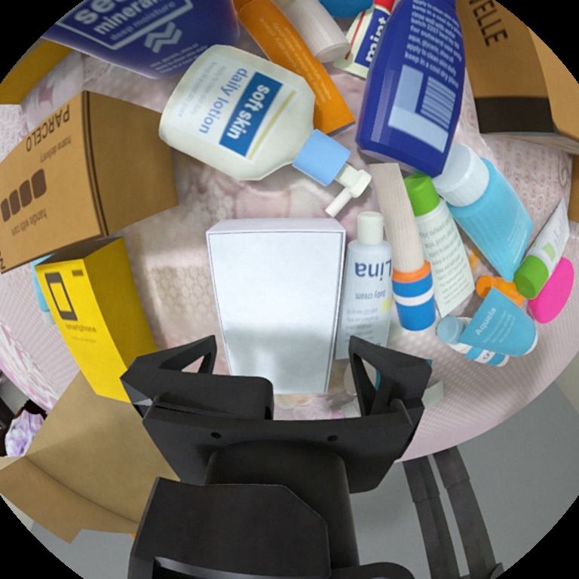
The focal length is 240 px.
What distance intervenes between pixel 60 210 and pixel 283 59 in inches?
6.66

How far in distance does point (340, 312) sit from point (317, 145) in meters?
0.139

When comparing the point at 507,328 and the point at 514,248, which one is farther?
the point at 507,328

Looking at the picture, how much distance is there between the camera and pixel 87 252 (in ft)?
0.510

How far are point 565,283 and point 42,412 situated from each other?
1340 millimetres

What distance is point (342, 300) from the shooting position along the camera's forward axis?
0.672ft

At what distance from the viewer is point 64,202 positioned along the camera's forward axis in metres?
0.085

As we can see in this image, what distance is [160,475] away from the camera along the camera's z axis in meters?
0.211

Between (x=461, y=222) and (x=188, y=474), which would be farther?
(x=461, y=222)

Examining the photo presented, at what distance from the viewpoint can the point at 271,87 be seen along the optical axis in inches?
4.24

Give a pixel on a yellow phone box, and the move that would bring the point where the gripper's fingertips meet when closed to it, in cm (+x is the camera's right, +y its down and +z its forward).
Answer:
(93,303), offset (-15.6, -2.8, -2.0)

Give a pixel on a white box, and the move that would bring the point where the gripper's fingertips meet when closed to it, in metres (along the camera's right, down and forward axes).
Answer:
(273, 277), offset (-0.006, -0.048, -0.008)

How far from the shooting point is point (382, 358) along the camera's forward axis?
11.4cm

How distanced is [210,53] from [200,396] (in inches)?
7.43

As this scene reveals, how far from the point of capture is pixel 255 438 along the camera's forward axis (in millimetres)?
72

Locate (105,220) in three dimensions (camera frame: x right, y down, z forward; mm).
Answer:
(-93, -35, 95)

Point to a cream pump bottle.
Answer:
(249, 140)

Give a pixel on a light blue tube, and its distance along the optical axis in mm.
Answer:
(482, 203), 130 mm

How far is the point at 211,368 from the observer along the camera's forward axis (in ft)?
0.530

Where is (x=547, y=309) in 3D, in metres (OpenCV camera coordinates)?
(0.350, 0.027, 0.198)

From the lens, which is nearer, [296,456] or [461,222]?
[296,456]
